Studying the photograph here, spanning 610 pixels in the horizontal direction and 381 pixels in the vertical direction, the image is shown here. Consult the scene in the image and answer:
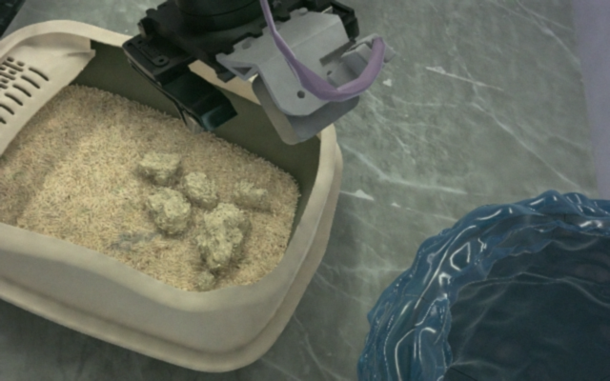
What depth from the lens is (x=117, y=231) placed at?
23.65 inches

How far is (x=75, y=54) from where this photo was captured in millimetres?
625

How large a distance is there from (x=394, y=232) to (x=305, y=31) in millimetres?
378

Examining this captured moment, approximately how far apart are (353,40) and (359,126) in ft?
1.35

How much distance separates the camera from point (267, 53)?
0.32 metres

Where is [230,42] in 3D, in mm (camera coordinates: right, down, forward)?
(-41, -81, 356)

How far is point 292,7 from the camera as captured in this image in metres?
0.37

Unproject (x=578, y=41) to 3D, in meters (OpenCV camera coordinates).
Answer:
(0.393, -0.215, 0.934)

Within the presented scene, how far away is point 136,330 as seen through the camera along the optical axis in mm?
489

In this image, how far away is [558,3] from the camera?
0.97 metres

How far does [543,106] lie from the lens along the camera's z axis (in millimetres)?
836

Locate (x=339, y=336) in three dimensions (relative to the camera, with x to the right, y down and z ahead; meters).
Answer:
(0.032, 0.134, 0.595)

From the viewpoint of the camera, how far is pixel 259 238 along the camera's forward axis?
0.62 m

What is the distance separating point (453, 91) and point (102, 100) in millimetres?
421

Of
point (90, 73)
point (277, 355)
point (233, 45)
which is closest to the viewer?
point (233, 45)

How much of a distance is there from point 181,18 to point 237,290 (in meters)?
0.19

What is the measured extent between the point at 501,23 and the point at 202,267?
57.8 centimetres

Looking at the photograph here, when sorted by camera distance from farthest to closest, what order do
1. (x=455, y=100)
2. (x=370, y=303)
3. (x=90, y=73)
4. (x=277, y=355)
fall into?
(x=455, y=100)
(x=90, y=73)
(x=370, y=303)
(x=277, y=355)

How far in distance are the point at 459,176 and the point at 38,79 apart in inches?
17.78

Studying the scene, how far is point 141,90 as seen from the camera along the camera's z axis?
0.68m

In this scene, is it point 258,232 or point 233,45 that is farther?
point 258,232

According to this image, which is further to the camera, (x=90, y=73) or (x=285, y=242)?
(x=90, y=73)

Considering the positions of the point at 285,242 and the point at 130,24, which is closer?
the point at 285,242
